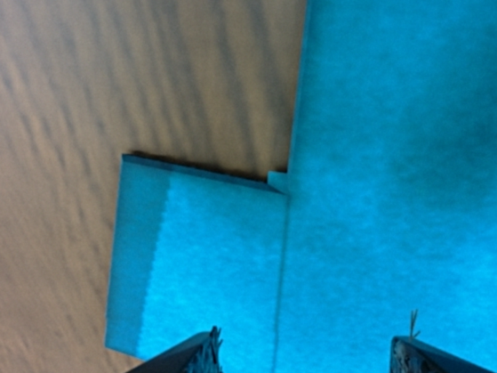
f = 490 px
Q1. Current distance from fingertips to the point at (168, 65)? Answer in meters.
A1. 0.081 meters

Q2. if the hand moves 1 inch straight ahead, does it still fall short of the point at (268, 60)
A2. Yep

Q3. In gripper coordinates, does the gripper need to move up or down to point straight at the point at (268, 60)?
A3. Up

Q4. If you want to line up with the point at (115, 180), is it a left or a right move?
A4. Left

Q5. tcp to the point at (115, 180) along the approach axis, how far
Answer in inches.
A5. 2.7 inches

